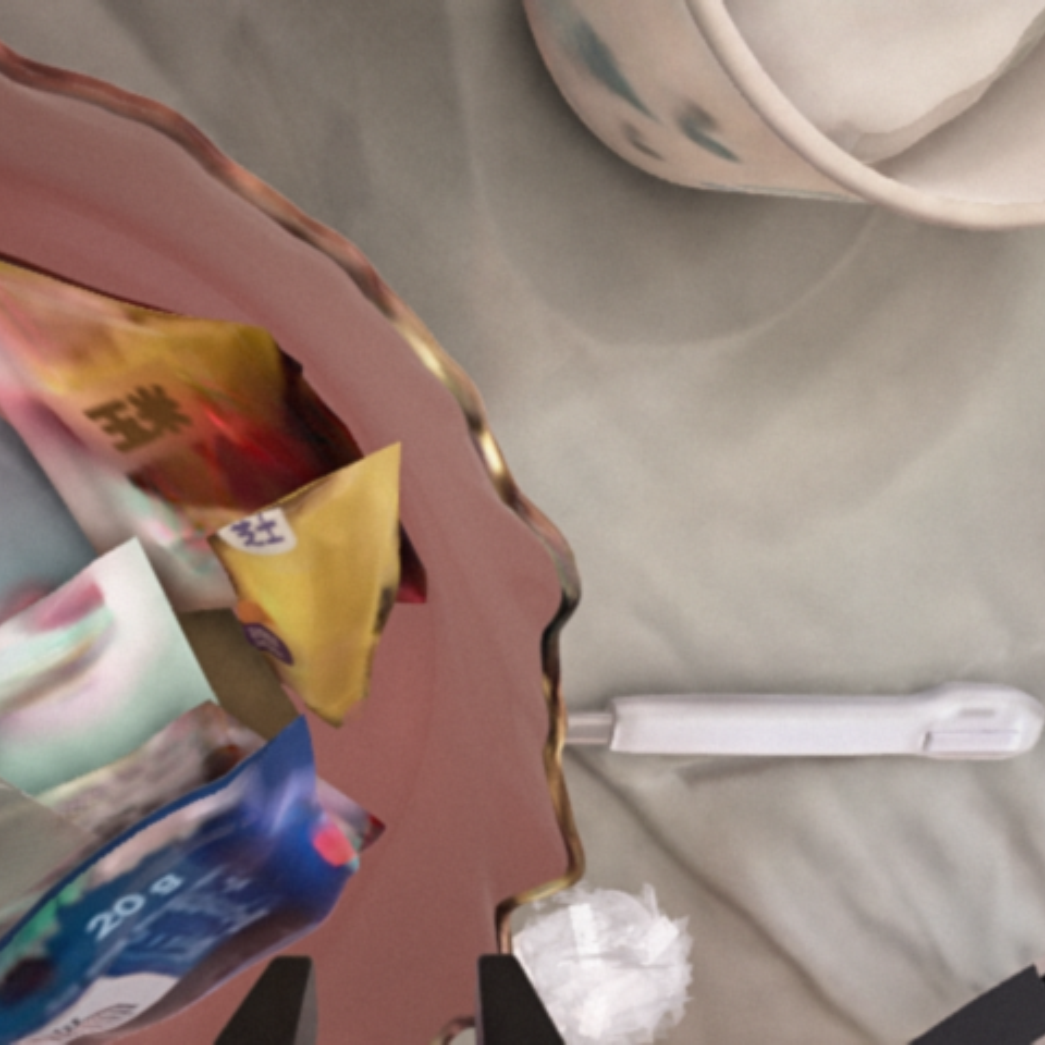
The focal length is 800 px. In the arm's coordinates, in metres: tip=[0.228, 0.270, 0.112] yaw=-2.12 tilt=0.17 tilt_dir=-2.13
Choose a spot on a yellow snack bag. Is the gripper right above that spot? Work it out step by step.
Yellow snack bag: at (323, 597)
Going straight down, the gripper lands at: (346, 639)
Offset right in the image ≈ -0.004 m
Offset up in the image ≈ 0.013 m
Image right, in the arm's axes = (cos(yaw), sin(yaw)) = (cos(-2.12), sin(-2.12)) = (-0.522, -0.853)
Image up, in the arm's axes = (-sin(yaw), cos(yaw)) = (0.853, -0.522)
Move = offset right × image right + offset up × image up = -0.004 × (-0.522, -0.853) + 0.013 × (0.853, -0.522) = (0.013, -0.003) m
Goal = tip + move = (0.228, 0.270) + (0.013, -0.003) = (0.241, 0.267) m
Length of the move = √(0.013² + (-0.003)²) = 0.013 m
Lined up (within 0.02 m)? 0.013 < 0.02, so yes
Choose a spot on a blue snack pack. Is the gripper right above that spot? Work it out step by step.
Blue snack pack: at (190, 911)
Going straight down, the gripper lands at: (346, 639)
Offset right in the image ≈ -0.032 m
Offset up in the image ≈ -0.040 m
Image right, in the arm's axes = (cos(yaw), sin(yaw)) = (cos(-2.12), sin(-2.12)) = (-0.522, -0.853)
Image up, in the arm's axes = (-sin(yaw), cos(yaw)) = (0.853, -0.522)
Move = offset right × image right + offset up × image up = -0.032 × (-0.522, -0.853) + (-0.040) × (0.853, -0.522) = (-0.017, 0.048) m
Goal = tip + move = (0.228, 0.270) + (-0.017, 0.048) = (0.211, 0.318) m
Length of the move = √((-0.017)² + 0.048²) = 0.051 m
Lined up (within 0.02 m)? 0.051 ≥ 0.02, so no
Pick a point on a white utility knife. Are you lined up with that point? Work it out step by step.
White utility knife: at (710, 717)
Going straight down, the gripper lands at: (346, 639)
Offset right in the image ≈ 0.093 m
Offset up in the image ≈ -0.041 m
Image right, in the arm's axes = (cos(yaw), sin(yaw)) = (cos(-2.12), sin(-2.12)) = (-0.522, -0.853)
Image up, in the arm's axes = (-sin(yaw), cos(yaw)) = (0.853, -0.522)
Move = offset right × image right + offset up × image up = 0.093 × (-0.522, -0.853) + (-0.041) × (0.853, -0.522) = (-0.084, -0.058) m
Goal = tip + move = (0.228, 0.270) + (-0.084, -0.058) = (0.144, 0.212) m
Length of the move = √((-0.084)² + (-0.058)²) = 0.102 m
Lined up (within 0.02 m)? 0.102 ≥ 0.02, so no
